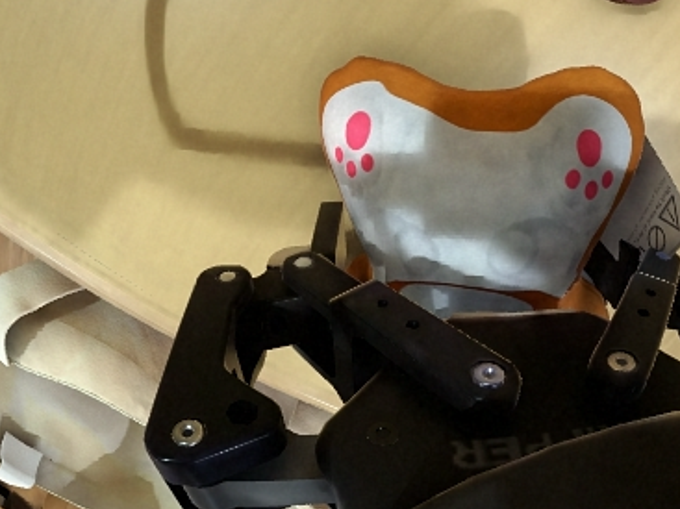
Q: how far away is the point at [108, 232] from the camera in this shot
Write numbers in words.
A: Nineteen centimetres.
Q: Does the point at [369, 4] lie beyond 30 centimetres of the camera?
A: No.
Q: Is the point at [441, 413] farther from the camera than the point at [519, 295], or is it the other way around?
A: The point at [519, 295].
